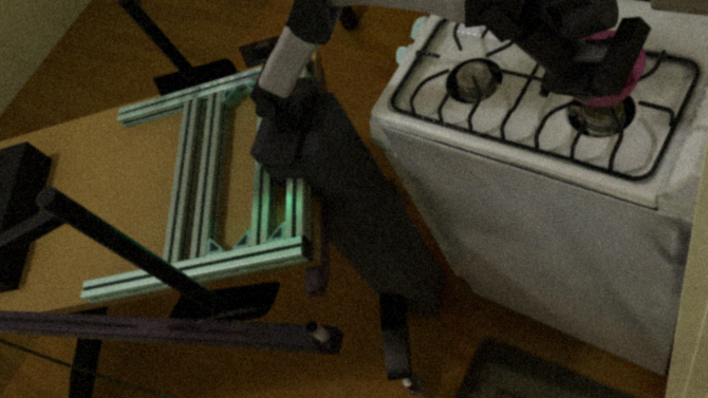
* **the burner grate @ (659,59) depth from viewpoint:** 95.8 centimetres
* **farther object (the spot at (654,351) | the spot at (297,221)):** the spot at (654,351)
* **less depth (the spot at (431,132) vs the spot at (253,82)):** the spot at (431,132)
* **depth of the spot at (659,89):** 99.3 centimetres
* **closer one (the spot at (670,185), the spot at (580,151)):** the spot at (670,185)
